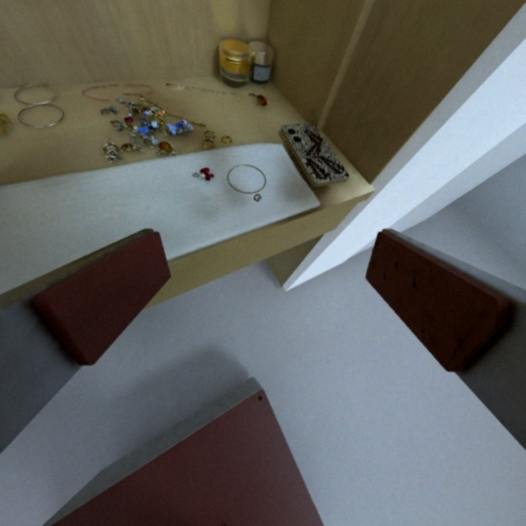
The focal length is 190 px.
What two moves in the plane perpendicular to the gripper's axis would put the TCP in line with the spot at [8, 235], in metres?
left 0.294 m, down 0.037 m
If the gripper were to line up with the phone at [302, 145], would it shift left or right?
right
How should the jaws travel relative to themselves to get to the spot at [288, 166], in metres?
right 0.037 m, up 0.034 m, forward 0.301 m
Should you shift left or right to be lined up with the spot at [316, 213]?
right
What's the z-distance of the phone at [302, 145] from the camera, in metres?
0.364 m
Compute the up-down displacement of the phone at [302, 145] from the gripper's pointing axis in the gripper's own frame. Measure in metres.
up 0.071 m
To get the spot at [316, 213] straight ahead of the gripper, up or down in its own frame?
down
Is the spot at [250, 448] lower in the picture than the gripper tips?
yes
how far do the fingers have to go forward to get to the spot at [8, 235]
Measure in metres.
0.126 m
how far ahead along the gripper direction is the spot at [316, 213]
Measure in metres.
0.253 m
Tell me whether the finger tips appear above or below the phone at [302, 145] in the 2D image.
below
